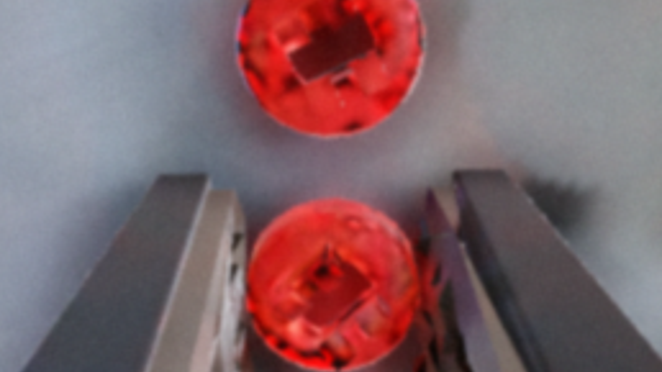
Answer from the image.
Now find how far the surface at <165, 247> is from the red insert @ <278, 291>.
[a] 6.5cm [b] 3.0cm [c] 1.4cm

[c] 1.4cm

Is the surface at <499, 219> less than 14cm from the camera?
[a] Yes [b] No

[a] Yes

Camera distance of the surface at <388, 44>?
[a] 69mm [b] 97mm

[a] 69mm

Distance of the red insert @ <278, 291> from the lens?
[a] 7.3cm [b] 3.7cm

[a] 7.3cm

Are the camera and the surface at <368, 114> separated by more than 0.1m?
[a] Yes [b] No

[b] No

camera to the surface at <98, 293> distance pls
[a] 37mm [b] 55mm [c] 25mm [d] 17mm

[b] 55mm

